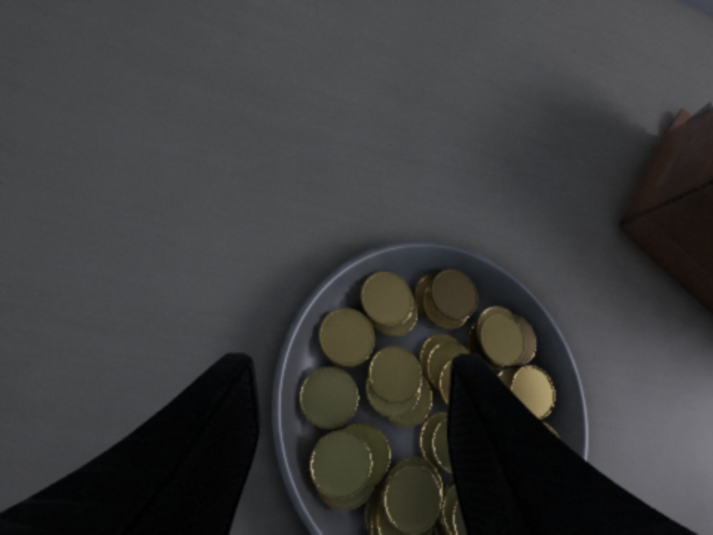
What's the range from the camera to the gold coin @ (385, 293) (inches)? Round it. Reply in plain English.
12 inches or so.
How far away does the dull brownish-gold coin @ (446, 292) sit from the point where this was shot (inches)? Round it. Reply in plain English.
About 13 inches from the camera.
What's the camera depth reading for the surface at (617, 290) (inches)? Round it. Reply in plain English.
About 15 inches.
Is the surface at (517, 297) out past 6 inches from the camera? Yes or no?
Yes.
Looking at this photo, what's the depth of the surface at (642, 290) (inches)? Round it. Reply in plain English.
Estimated at 15 inches.
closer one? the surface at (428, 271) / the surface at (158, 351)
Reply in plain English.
That's the surface at (158, 351).
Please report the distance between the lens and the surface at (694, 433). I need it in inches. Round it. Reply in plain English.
Approximately 14 inches.
